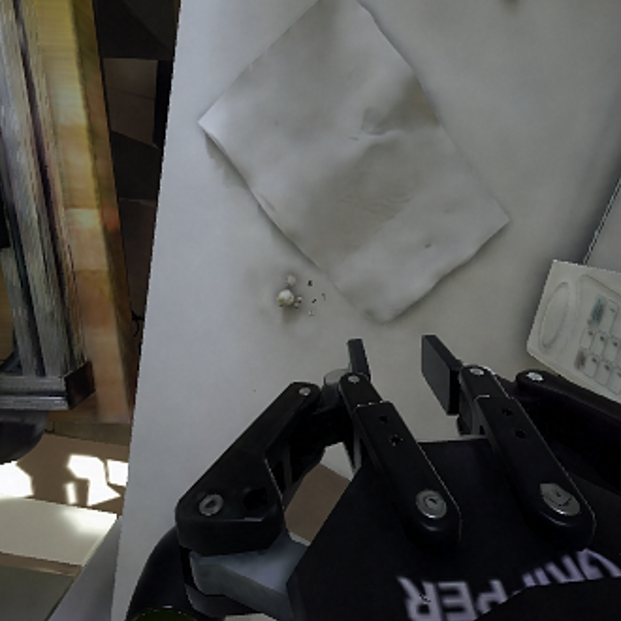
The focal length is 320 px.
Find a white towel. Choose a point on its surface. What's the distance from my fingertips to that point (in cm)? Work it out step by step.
Where the fingertips would meet: at (391, 355), depth ≈ 16.7 cm
White towel: at (307, 125), depth ≈ 30.6 cm
Forward = object depth - fingertip depth = 30.6 - 16.7 = 13.9 cm
Right of the fingertips ≈ -5.3 cm
Down from the fingertips ≈ -18.9 cm
Straight-line distance = sqrt(forward^2 + right^2 + down^2) = sqrt(13.9^2 + (-5.3)^2 + (-18.9)^2) = 24.1 cm
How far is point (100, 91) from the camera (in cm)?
31.8
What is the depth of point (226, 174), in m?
0.318
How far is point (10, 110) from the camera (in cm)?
26.6
